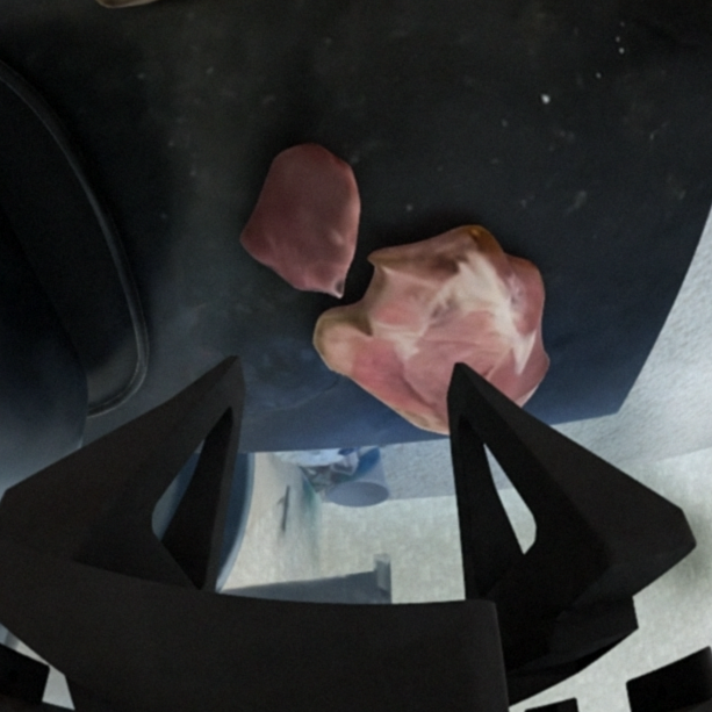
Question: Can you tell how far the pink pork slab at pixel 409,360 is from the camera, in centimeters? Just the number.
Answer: 19.8

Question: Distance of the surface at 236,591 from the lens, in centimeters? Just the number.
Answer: 65.7

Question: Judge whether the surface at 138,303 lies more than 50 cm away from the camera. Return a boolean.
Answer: False

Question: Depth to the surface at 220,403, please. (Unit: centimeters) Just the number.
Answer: 9.6

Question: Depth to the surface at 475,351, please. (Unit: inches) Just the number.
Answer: 7.2

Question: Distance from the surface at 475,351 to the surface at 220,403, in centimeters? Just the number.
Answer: 12.2

